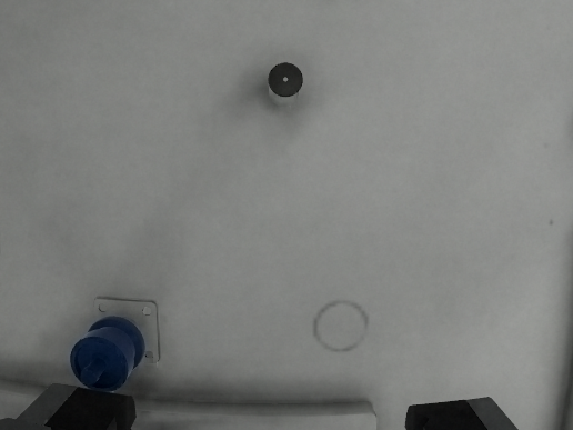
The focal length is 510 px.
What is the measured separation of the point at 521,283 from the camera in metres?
0.135

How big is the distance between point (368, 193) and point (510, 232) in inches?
1.67

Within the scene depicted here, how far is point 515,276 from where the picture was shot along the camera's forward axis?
13.5 cm

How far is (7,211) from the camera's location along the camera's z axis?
0.129 meters

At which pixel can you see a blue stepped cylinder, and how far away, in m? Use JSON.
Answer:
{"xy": [120, 340], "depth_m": 0.109}

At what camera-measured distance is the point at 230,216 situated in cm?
13.1

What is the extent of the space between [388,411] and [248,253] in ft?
0.198

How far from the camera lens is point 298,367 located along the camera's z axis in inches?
5.32

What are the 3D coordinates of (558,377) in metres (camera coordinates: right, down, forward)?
(0.082, 0.053, 0.138)

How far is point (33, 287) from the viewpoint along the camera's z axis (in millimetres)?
131

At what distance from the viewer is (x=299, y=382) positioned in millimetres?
136

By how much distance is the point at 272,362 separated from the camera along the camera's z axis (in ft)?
0.442

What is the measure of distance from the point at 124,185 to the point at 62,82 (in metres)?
0.033

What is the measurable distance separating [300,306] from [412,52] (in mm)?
73

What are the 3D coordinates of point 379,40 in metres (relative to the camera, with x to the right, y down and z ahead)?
(0.025, -0.045, 0.127)
